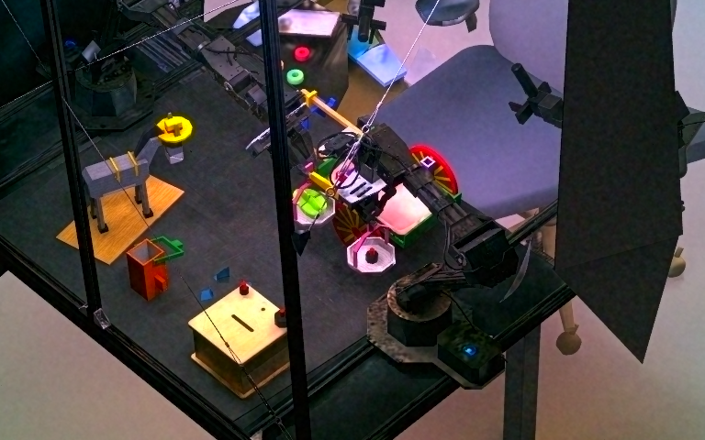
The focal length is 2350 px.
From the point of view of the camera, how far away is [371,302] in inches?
182.99

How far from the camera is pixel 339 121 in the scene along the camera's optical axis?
481.7 centimetres

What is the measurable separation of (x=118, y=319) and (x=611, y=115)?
107.4 cm

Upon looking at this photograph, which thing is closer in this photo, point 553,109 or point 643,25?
point 643,25

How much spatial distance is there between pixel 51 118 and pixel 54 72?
899 millimetres

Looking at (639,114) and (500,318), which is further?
(500,318)

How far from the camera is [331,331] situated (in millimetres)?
4596

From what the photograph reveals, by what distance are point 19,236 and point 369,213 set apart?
80.9 cm

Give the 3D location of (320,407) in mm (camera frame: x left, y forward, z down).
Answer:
(60, 4462, 356)

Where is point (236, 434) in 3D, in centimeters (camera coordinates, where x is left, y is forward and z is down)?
(21.7, 439.4, 40.2)

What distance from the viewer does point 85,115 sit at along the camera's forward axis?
5.011 meters

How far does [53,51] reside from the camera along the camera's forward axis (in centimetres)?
410.7

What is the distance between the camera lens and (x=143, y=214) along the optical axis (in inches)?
189.78

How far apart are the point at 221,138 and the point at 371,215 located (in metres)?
0.614

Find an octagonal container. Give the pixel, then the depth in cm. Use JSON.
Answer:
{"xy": [353, 259], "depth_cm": 453.4}

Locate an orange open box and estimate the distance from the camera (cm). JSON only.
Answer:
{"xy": [142, 282], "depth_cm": 463.5}

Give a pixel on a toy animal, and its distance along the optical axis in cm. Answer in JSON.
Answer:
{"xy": [125, 164], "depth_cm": 472.3}

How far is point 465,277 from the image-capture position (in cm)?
420.5

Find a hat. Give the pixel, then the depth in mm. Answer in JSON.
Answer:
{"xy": [165, 127], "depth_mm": 4718}

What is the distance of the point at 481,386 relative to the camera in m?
4.454

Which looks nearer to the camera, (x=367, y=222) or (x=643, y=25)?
(x=643, y=25)
